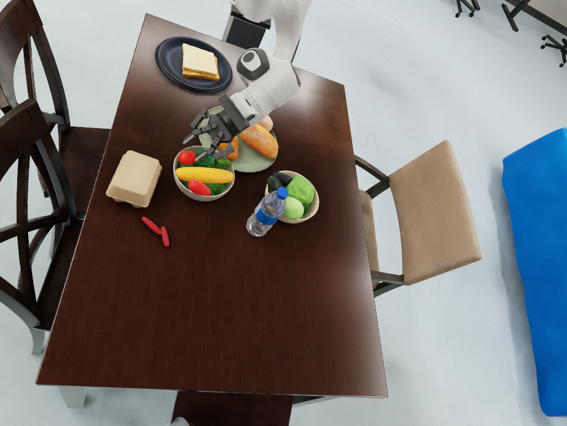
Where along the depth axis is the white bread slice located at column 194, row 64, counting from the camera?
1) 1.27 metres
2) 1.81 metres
1
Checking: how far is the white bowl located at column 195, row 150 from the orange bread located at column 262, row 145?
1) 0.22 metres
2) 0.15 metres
1
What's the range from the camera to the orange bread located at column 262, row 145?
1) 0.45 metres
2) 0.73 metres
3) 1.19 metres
3
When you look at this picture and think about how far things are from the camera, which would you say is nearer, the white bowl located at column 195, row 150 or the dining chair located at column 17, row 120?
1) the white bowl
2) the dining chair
2
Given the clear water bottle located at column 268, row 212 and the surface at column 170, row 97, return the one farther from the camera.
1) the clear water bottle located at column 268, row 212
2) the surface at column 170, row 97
2
